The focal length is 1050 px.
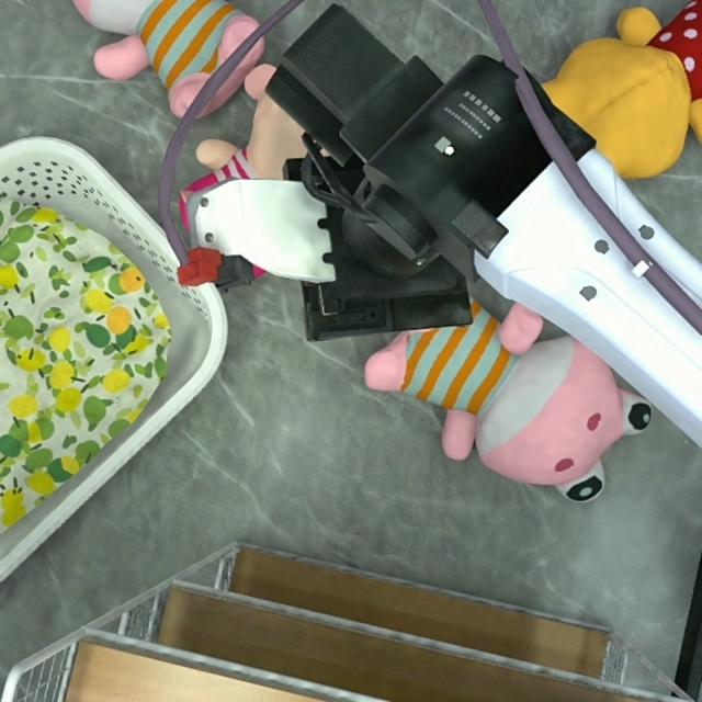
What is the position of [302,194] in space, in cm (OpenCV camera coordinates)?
(-2.7, -8.7, 58.8)

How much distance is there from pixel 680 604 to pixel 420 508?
8.42 inches

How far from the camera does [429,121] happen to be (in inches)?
16.90

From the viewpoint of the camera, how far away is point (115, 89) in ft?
2.89

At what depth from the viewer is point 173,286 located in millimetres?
852

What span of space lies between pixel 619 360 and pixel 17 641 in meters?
0.61

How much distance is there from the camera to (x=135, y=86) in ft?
2.88

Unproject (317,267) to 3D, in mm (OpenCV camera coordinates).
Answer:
(-19, -47, 584)

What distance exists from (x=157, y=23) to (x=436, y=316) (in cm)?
36.5

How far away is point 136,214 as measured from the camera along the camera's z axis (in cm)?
77.4

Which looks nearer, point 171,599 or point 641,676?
point 171,599

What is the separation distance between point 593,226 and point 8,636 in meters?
0.63

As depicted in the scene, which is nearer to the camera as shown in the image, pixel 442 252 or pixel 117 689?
pixel 117 689

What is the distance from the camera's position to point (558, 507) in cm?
82.9

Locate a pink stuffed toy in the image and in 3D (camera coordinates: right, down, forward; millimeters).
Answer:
[536,428], at (132, 55, 748)

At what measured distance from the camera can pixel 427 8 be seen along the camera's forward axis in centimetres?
87.5

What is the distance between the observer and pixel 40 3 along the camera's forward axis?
35.07 inches

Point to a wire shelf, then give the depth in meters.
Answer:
(201, 659), 0.427 meters
